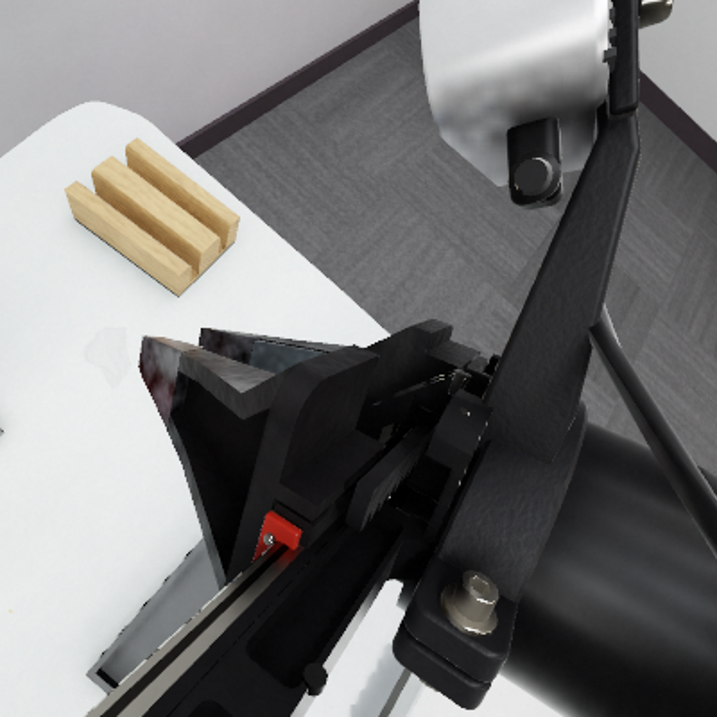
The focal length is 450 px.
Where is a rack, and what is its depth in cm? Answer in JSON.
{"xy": [192, 235], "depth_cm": 37.7}
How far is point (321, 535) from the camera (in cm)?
7.7
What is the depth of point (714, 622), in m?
0.07
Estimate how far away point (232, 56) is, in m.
1.08
